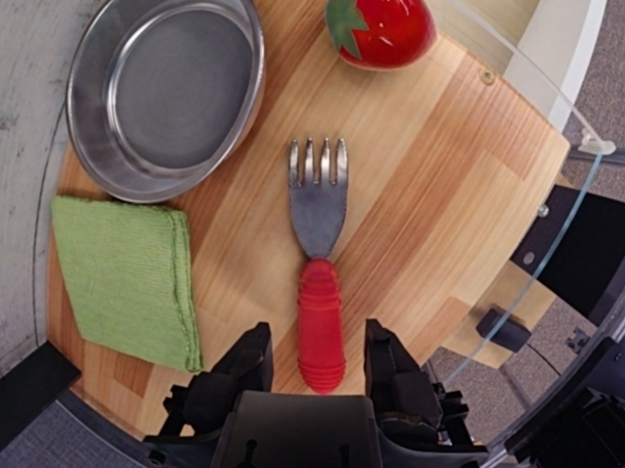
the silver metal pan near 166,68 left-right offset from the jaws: left by 7.3 cm
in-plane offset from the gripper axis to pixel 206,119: left by 5.0 cm; up by 9.3 cm
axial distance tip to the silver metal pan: 2.5 cm
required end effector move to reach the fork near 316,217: left by 0.1 cm; up by 4.9 cm; forward by 2.2 cm
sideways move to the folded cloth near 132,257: left by 9.8 cm
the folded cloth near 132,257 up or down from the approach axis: up
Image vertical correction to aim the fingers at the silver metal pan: up
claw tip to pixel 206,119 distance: 10.9 cm
